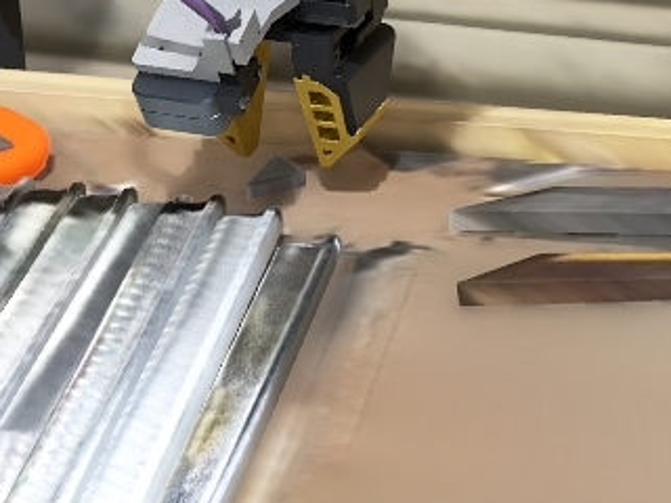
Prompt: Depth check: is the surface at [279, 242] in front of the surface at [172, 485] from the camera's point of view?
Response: No

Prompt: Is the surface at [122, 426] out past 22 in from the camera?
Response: Yes

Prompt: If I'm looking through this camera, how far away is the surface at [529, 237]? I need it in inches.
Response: 47.0

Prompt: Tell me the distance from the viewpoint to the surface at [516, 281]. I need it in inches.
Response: 44.7

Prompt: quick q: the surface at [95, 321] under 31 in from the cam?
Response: No

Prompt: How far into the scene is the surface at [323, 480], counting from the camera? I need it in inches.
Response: 40.4

